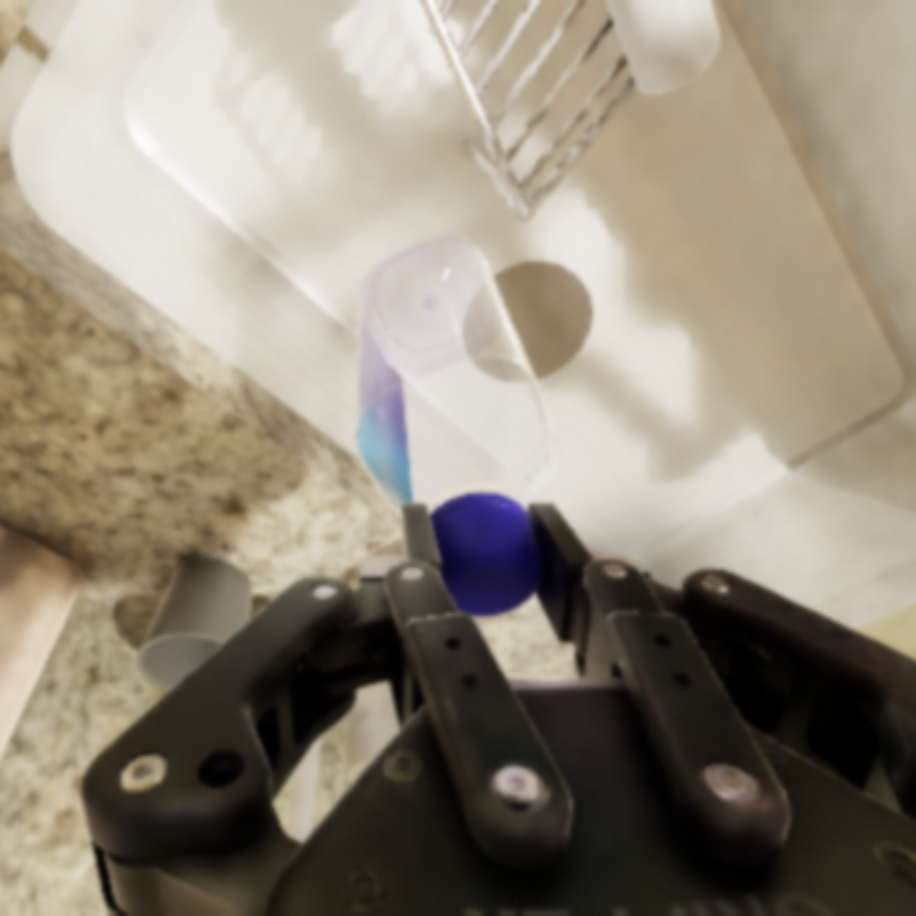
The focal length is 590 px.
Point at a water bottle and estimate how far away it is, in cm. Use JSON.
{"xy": [433, 380], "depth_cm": 17.6}
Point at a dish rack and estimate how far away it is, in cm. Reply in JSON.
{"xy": [431, 8], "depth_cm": 22.0}
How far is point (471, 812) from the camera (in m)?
0.068
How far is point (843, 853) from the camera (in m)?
0.068
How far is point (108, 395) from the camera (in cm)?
27.7
